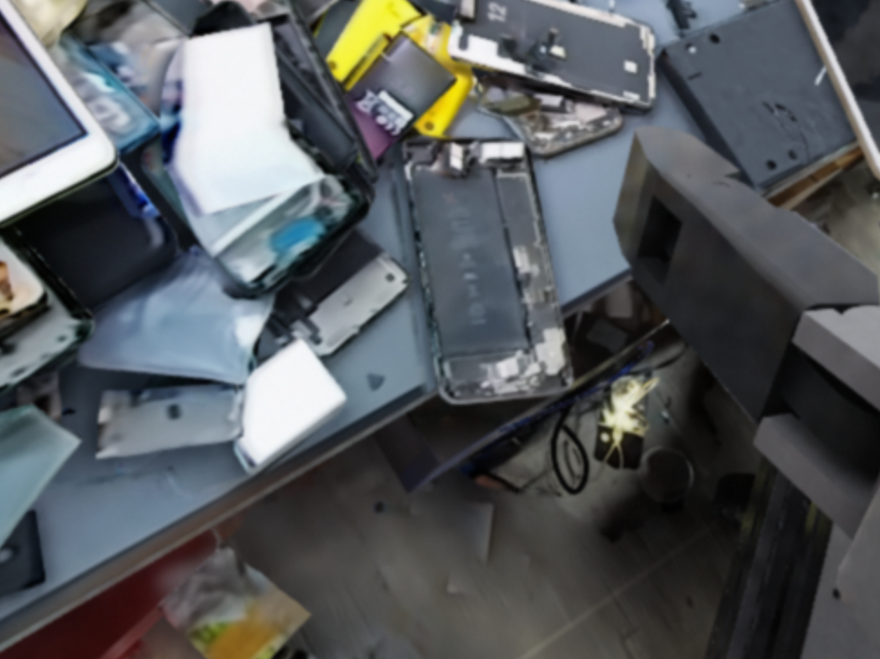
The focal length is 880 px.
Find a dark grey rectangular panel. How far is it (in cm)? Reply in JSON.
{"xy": [779, 112], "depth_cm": 56.2}
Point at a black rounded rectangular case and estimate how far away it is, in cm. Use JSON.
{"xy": [237, 239], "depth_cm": 43.2}
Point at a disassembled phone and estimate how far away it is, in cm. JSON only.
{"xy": [609, 56], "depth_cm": 55.4}
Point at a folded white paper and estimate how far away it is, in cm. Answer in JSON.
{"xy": [208, 163], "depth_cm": 43.2}
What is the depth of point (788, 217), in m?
0.271
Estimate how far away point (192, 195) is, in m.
0.432
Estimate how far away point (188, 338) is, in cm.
41.6
